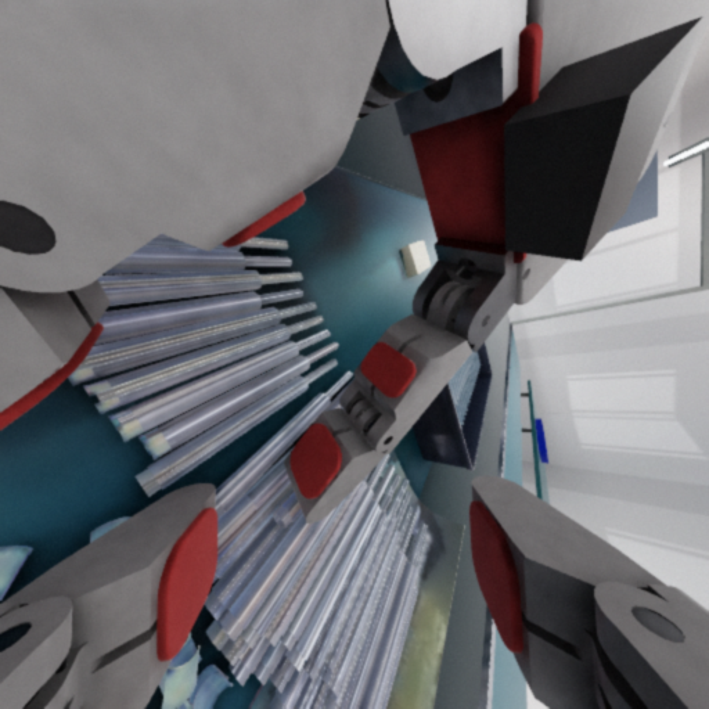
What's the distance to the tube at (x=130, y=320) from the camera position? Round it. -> 9 cm.
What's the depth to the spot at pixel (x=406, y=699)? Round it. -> Around 16 cm.
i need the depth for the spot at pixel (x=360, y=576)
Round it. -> It's about 16 cm away.
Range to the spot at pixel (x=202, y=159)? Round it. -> About 3 cm.
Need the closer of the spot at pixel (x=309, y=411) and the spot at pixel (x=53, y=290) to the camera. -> The spot at pixel (x=53, y=290) is closer.
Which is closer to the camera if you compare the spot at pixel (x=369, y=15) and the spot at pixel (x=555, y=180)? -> The spot at pixel (x=369, y=15) is closer to the camera.
